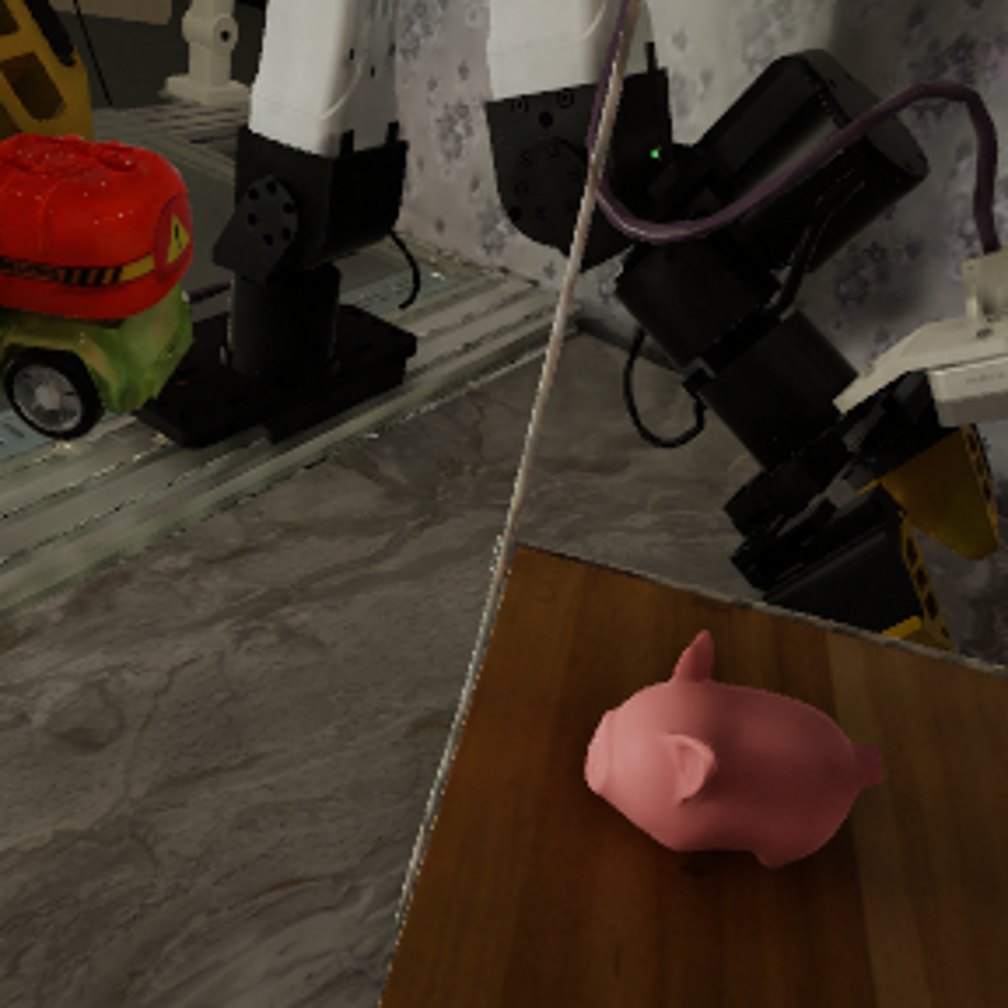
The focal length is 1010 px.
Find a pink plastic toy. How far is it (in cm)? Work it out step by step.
Location: (705, 789)
Endpoints: (672, 850), (780, 693)
Apparent size = sqrt((780 - 672)^2 + (850 - 693)^2) = 191 px
Physical size ≈ 3.5 cm
Depth = focal length * physical size / apparent size = 1010 * 3.5 / 191 = 18.5 cm
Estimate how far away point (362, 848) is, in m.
0.366
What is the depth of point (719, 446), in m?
0.662
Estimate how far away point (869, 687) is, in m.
0.233
